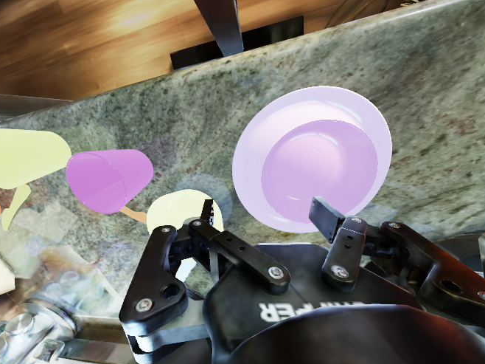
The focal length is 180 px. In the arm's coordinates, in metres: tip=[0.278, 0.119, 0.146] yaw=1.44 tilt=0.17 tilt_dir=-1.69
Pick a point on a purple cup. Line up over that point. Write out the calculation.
Purple cup: at (102, 180)
Spot straight below the gripper: (258, 173)
Gap right in the image ≈ -0.220 m
Gap up in the image ≈ -0.005 m
Image right, in the arm's axes = (cos(yaw), sin(yaw)) = (cos(1.44), sin(1.44)) = (0.130, 0.991)
Image up, in the arm's axes = (-sin(yaw), cos(yaw)) = (-0.991, 0.130)
Move = gap right * image right + gap up * image up = -0.220 * (0.130, 0.991) + (-0.005) * (-0.991, 0.130) = (-0.024, -0.219) m
Target = tip + move = (0.278, 0.119) + (-0.024, -0.219) = (0.254, -0.100) m
Distance to move = sqrt((-0.024)^2 + (-0.219)^2) = 0.220 m
Lined up before the move (within 0.02 m)? 0.220 >= 0.02, so no
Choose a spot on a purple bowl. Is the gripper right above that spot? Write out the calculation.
Purple bowl: at (347, 159)
Spot straight below the gripper: (258, 173)
Gap right in the image ≈ 0.108 m
Gap up in the image ≈ 0.023 m
Image right, in the arm's axes = (cos(yaw), sin(yaw)) = (cos(1.44), sin(1.44)) = (0.130, 0.991)
Image up, in the arm's axes = (-sin(yaw), cos(yaw)) = (-0.991, 0.130)
Move = gap right * image right + gap up * image up = 0.108 * (0.130, 0.991) + 0.023 * (-0.991, 0.130) = (-0.009, 0.110) m
Target = tip + move = (0.278, 0.119) + (-0.009, 0.110) = (0.269, 0.229) m
Distance to move = sqrt((-0.009)^2 + 0.110^2) = 0.110 m
Lined up (within 0.02 m)? 0.110 >= 0.02, so no
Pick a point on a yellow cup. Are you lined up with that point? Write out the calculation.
Yellow cup: at (9, 148)
Spot straight below the gripper: (258, 173)
Gap right in the image ≈ -0.296 m
Gap up in the image ≈ 0.046 m
Image right, in the arm's axes = (cos(yaw), sin(yaw)) = (cos(1.44), sin(1.44)) = (0.130, 0.991)
Image up, in the arm's axes = (-sin(yaw), cos(yaw)) = (-0.991, 0.130)
Move = gap right * image right + gap up * image up = -0.296 * (0.130, 0.991) + 0.046 * (-0.991, 0.130) = (-0.084, -0.287) m
Target = tip + move = (0.278, 0.119) + (-0.084, -0.287) = (0.194, -0.168) m
Distance to move = sqrt((-0.084)^2 + (-0.287)^2) = 0.299 m
Lined up (within 0.02 m)? 0.299 >= 0.02, so no
